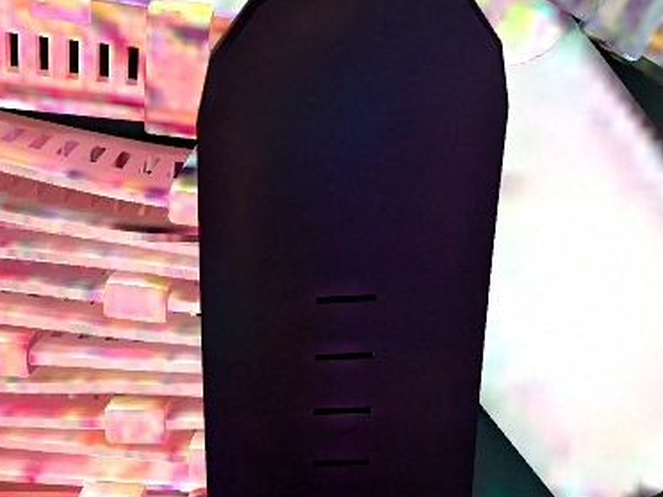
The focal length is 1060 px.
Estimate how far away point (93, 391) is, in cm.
17.8
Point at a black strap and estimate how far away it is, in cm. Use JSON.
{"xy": [353, 52], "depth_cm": 6.4}
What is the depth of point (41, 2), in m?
0.172
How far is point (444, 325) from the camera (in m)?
0.074
